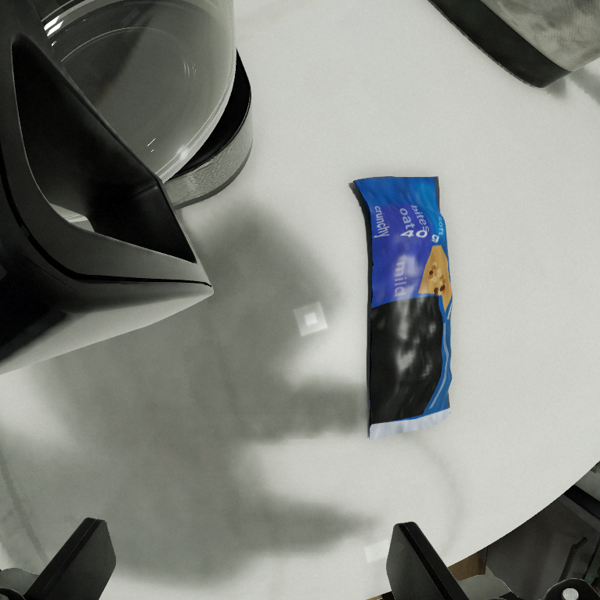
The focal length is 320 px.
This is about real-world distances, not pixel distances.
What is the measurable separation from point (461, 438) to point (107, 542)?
7.92 inches

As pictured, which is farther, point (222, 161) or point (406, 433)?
point (406, 433)

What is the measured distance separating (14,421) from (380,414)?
9.45 inches

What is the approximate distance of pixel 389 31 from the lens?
167 millimetres

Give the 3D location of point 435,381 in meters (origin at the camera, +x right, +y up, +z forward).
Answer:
(0.075, -0.044, 0.164)

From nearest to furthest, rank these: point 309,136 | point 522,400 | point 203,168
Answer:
point 203,168, point 309,136, point 522,400

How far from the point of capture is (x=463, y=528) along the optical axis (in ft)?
0.618

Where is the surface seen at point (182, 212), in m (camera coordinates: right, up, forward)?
(-0.061, 0.046, 0.158)

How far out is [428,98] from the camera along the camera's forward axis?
0.171m

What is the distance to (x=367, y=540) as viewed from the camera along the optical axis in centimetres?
17.9

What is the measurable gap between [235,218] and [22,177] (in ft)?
0.481

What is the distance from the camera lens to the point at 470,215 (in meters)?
0.176

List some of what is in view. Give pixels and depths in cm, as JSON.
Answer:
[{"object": "blue black packet", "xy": [405, 388], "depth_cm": 16.3}]

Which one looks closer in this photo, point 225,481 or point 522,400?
point 225,481

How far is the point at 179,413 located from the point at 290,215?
12.3 cm

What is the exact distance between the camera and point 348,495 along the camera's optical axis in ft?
0.575

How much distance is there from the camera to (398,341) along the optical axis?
0.529ft

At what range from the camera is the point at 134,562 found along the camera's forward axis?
162mm
